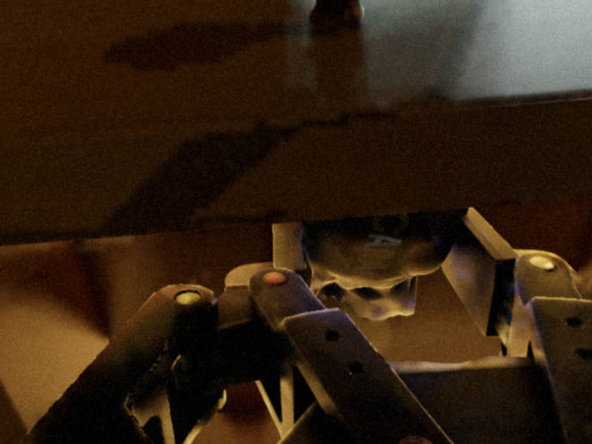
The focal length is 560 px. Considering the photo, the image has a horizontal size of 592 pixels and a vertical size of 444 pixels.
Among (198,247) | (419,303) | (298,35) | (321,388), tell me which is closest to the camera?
(321,388)

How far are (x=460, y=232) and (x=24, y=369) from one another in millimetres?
119

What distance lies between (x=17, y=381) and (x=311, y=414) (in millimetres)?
88

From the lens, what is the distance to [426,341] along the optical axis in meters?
0.227

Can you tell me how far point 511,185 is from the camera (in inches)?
3.55

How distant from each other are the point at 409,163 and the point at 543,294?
0.149 ft

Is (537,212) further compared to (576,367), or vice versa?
(537,212)

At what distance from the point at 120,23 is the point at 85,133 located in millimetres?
49

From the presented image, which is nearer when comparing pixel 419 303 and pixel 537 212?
pixel 537 212

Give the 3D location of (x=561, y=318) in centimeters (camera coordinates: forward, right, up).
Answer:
(9.7, 4.5, -1.6)

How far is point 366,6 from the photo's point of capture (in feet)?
0.401

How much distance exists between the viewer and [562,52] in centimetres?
9.7

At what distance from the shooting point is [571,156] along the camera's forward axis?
3.49 inches

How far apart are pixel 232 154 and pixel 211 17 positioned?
0.051 metres

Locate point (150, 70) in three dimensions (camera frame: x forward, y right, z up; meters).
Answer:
(0.100, -0.026, 0.027)

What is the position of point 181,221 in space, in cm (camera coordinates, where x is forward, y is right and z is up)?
(9.0, -1.8, 0.0)

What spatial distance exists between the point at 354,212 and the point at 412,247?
0.219 feet

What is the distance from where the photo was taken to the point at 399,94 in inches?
3.45

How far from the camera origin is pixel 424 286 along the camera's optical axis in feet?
0.683

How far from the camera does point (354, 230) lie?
14.9 cm

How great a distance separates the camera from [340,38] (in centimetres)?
10.8

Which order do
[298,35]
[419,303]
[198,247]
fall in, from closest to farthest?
[298,35]
[198,247]
[419,303]

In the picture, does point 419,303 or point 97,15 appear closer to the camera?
point 97,15
